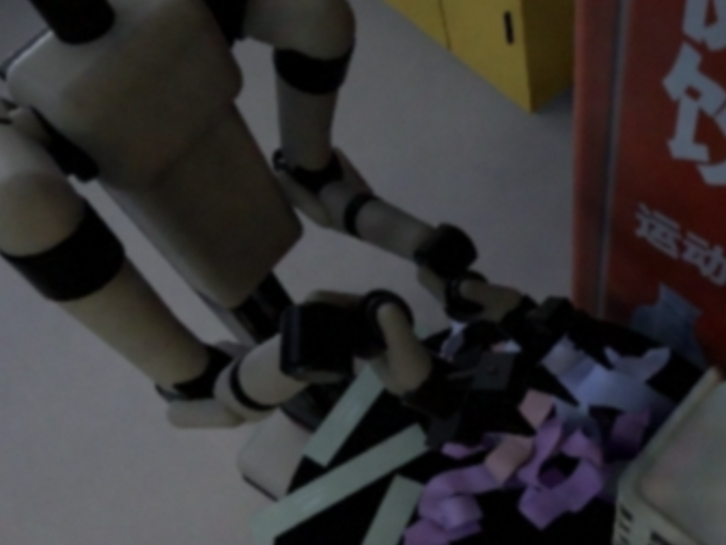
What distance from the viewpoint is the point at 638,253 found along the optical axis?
1.131 m

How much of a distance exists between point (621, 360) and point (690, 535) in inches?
15.17

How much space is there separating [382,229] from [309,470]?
16.56 inches

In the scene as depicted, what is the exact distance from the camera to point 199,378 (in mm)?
916

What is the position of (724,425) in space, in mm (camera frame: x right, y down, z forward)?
(411, 171, 809)

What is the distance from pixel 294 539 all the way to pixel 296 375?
56.6 cm

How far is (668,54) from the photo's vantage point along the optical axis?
816 millimetres

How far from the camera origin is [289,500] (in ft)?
3.966

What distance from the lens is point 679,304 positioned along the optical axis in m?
1.117

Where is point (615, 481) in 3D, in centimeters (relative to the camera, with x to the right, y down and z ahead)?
(35.7, 29.8, 103.8)

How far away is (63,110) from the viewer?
83.8 centimetres

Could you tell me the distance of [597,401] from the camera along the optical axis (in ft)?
3.411

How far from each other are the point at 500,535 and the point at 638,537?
0.273 m

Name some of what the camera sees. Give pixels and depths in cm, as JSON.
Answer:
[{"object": "pale green band", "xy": [378, 543], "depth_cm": 113.3}, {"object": "purple band", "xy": [541, 500], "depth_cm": 107.6}]

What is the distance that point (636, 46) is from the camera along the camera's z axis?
85.5 centimetres
